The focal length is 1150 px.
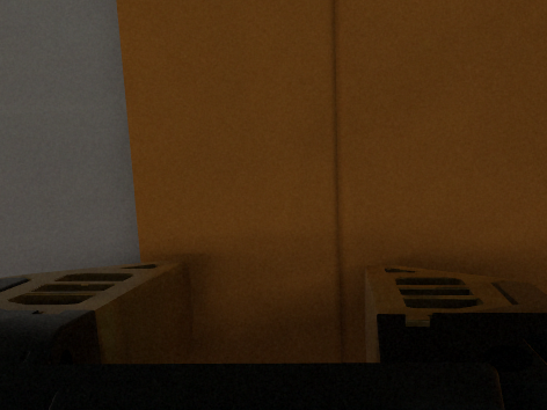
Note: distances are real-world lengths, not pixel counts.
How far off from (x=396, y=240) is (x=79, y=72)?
6.9cm

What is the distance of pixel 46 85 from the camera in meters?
0.220

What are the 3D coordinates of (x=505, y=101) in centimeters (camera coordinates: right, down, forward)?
(4.4, -2.0, 21.5)

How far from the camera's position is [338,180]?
8.80 inches

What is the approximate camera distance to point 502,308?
5.91 inches

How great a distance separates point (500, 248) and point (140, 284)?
8.2 cm

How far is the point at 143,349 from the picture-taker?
17.9cm

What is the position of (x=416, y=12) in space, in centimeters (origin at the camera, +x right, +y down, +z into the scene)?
(2.6, -3.5, 20.9)

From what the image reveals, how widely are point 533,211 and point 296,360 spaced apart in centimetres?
5.8

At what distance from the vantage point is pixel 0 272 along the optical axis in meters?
0.236

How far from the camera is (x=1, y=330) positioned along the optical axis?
13.8cm

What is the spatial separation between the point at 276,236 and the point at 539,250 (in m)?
0.053

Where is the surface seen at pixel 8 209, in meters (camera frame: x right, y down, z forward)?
(-0.051, 0.001, 0.230)

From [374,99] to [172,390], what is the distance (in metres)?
0.104

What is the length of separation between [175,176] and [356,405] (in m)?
0.110

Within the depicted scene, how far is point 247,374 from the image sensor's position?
127mm

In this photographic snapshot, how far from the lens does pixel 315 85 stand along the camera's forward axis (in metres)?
0.215

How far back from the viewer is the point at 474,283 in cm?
17.9
